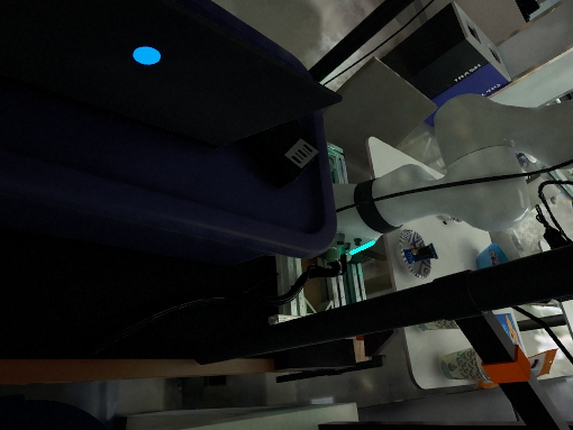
The patterned paper bowl near (x=411, y=237) lies at a distance from pixel (x=514, y=410) of about 120.8 centimeters.
The patterned paper bowl near (x=411, y=237) lies at roughly 112.4 centimeters from the camera.
The additional distance from the camera to pixel (x=514, y=410), beyond pixel (x=560, y=140), is 112.0 centimeters.
Measured from the camera, pixel (x=358, y=134) sits behind pixel (x=163, y=73) by 125.7 centimeters.
The estimated distance from pixel (x=323, y=192) to pixel (x=560, y=140) is 38.1 centimeters.
The range from the camera to pixel (x=323, y=192) is 61.1 centimeters.
Pixel (x=89, y=164) sits 38.5 centimeters from the camera.
The camera's distance to pixel (x=164, y=162) comes out to 44.6 centimeters.
